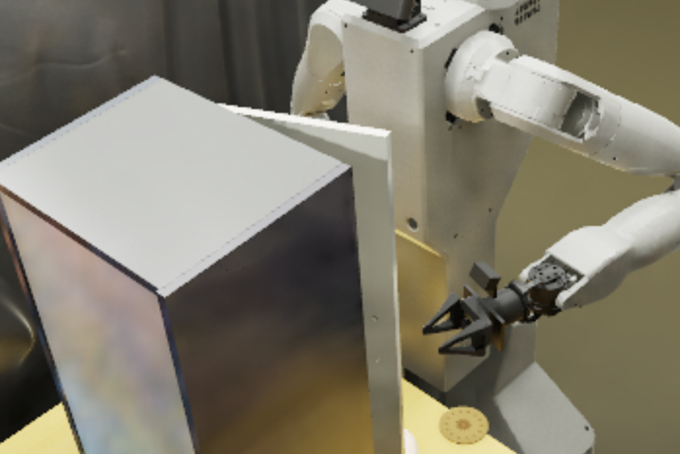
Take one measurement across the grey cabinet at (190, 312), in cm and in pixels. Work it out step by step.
Real size ≈ 54.6 cm
Edges: (33, 320), (397, 303)
Apparent size = √((397 - 33)² + (320 - 303)²) = 364 px
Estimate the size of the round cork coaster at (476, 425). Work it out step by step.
Real size ≈ 9.9 cm
Edges: (438, 425), (489, 425)
Apparent size = 489 - 438 = 51 px
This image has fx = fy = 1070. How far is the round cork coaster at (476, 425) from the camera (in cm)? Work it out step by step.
Distance = focal length · real size / apparent size = 1070 · 9.9 / 51 = 207.7 cm
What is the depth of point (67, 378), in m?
1.642
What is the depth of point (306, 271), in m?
1.358
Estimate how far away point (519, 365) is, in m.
2.586
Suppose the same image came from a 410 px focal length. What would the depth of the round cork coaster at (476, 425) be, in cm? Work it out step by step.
Distance = focal length · real size / apparent size = 410 · 9.9 / 51 = 79.6 cm
